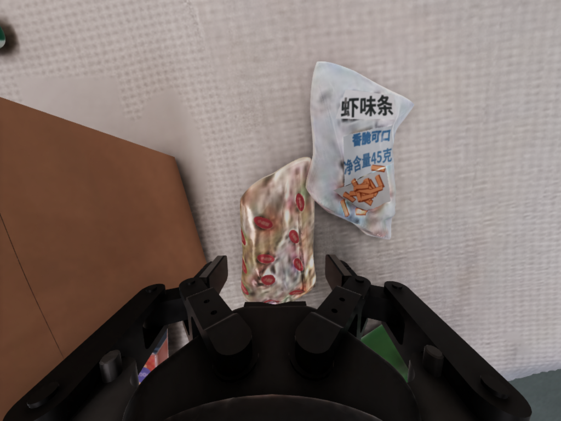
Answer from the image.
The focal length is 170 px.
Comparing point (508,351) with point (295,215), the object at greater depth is point (508,351).
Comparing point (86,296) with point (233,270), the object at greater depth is point (233,270).
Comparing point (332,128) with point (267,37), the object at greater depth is point (267,37).
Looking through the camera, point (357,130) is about 15.2 cm away.
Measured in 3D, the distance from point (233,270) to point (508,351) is 41.8 cm.
